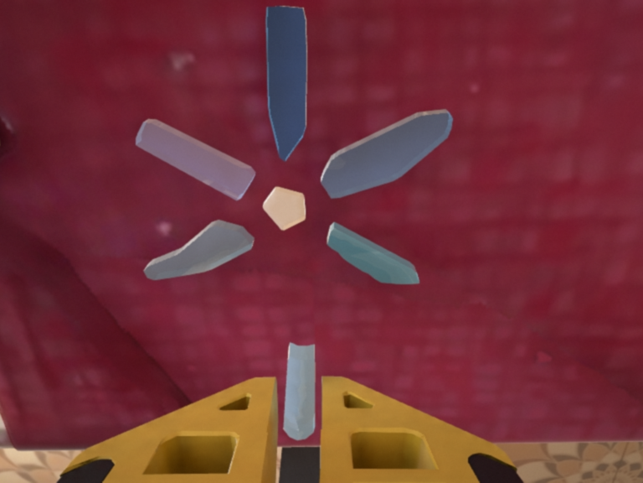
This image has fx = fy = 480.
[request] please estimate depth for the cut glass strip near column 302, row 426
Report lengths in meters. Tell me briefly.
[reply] Roughly 0.091 m.
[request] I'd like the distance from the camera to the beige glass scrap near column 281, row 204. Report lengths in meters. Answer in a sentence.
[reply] It's 0.113 m away.
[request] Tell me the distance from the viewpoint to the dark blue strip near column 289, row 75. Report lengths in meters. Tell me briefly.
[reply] Roughly 0.099 m from the viewpoint.
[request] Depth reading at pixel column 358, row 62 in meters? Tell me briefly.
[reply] About 0.102 m from the camera.
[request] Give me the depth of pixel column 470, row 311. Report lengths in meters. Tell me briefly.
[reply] Around 0.131 m.
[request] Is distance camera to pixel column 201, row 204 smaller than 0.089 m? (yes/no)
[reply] No.
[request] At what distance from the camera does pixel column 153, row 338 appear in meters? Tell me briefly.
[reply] About 0.136 m.
